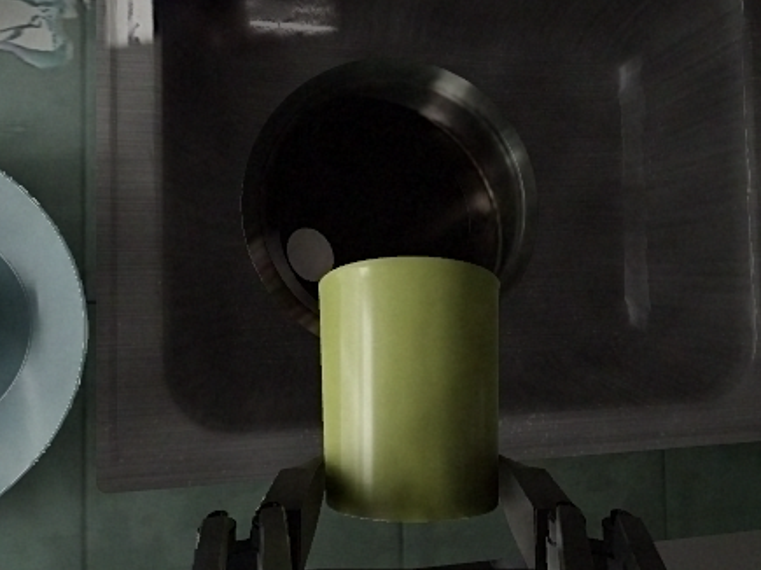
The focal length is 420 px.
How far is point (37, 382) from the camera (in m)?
0.256
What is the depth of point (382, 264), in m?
0.156
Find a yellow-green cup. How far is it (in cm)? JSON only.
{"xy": [404, 443], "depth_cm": 13.8}
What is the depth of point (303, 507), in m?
0.123
